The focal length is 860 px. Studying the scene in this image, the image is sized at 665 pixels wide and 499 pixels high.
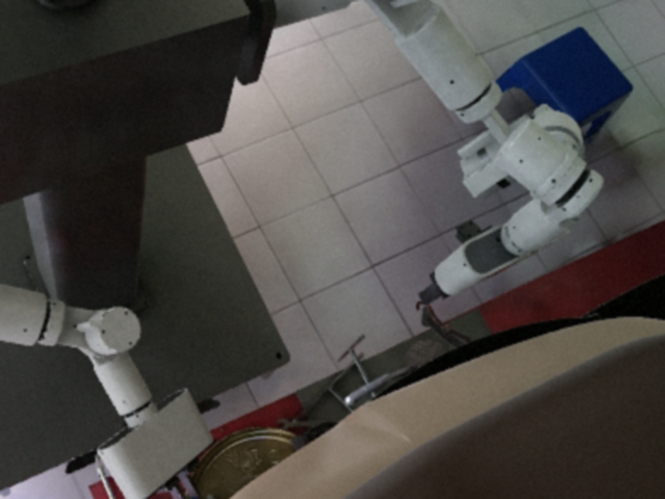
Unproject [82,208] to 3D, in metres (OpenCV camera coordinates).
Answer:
(-0.319, -0.052, 1.088)

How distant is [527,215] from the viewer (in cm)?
98.9

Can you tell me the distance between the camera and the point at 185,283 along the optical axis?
1598 millimetres

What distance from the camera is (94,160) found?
950mm

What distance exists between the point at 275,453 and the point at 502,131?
68.8 cm

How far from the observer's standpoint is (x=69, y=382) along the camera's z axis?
1482mm

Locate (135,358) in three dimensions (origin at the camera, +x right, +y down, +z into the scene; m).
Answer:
(-0.353, 0.195, 1.525)

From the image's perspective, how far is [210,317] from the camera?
5.203ft

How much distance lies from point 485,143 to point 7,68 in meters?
0.666

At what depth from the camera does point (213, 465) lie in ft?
4.762

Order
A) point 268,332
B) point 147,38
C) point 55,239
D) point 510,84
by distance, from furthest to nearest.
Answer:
point 510,84
point 268,332
point 55,239
point 147,38

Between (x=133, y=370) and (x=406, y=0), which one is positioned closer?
(x=406, y=0)

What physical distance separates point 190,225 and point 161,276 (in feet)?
0.390

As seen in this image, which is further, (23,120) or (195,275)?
(195,275)

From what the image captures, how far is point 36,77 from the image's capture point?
757 millimetres

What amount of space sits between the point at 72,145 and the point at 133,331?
319 millimetres

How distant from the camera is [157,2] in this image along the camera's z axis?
2.661 ft
